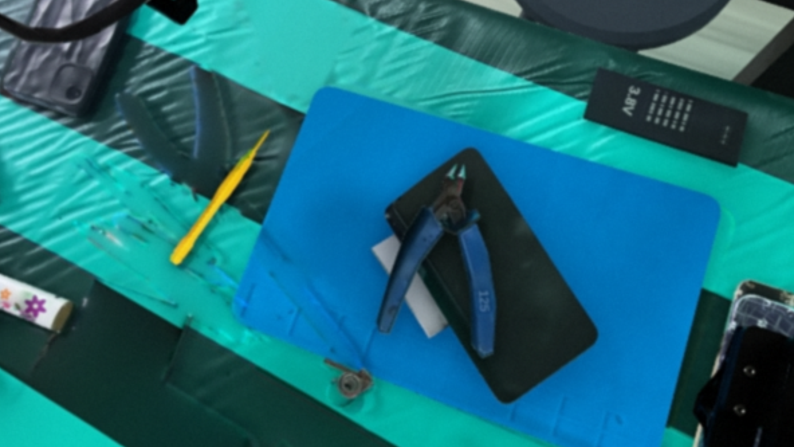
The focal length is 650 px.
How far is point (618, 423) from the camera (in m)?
0.411
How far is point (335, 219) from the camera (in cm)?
46.6
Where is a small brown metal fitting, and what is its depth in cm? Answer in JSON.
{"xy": [345, 383], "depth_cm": 43.0}
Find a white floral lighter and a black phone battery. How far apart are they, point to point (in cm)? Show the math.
White floral lighter: pixel (35, 305), depth ~ 46.9 cm
Black phone battery: pixel (712, 136), depth ~ 45.2 cm
Difference in the image plane ~ 48.9 cm
Depth difference = 46.9 - 45.2 = 1.7 cm
Total distance = sqrt(difference in the image plane**2 + depth difference**2) = sqrt(48.9**2 + 1.7**2) = 48.9 cm
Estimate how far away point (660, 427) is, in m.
0.408
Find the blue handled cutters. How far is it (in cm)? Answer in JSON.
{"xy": [411, 255], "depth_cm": 42.6}
